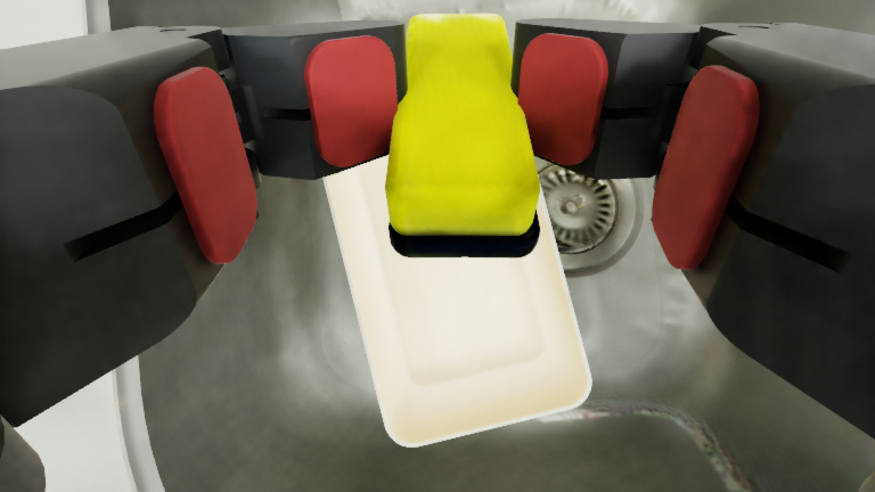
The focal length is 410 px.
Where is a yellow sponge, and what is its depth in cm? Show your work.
Position in the image: (485, 153)
Edge pixels: (391, 136), (529, 136)
Apparent span = 529 - 391 = 138 px
True span ≈ 4.0 cm
Distance from the camera = focal length * true span / apparent span = 410 * 4.0 / 138 = 11.9 cm
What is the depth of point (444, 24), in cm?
17.0
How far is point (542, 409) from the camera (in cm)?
24.2
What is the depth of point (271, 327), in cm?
32.4
